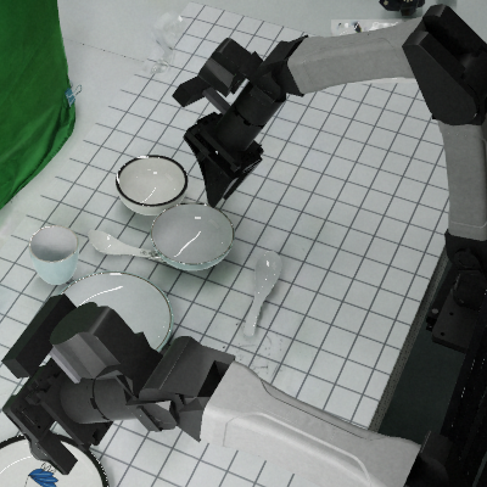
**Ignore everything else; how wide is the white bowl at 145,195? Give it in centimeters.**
About 11 centimeters

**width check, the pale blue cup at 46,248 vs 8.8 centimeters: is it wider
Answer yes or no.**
No

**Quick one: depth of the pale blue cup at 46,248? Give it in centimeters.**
About 169 centimeters

